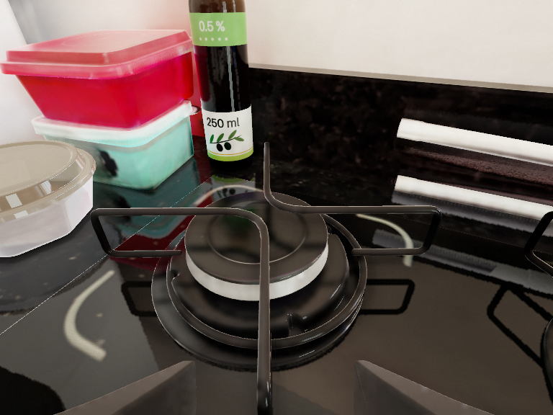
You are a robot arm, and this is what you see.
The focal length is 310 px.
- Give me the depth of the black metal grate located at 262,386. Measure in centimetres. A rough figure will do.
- I'd say 10 centimetres.
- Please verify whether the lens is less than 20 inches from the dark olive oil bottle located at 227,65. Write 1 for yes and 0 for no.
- 1
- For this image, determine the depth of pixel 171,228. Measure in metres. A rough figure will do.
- 0.25 metres.
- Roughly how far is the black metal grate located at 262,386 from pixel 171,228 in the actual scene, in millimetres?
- ~178 millimetres
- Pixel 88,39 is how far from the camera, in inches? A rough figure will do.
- Around 12 inches.
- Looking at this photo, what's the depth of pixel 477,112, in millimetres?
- I'd say 254 millimetres.
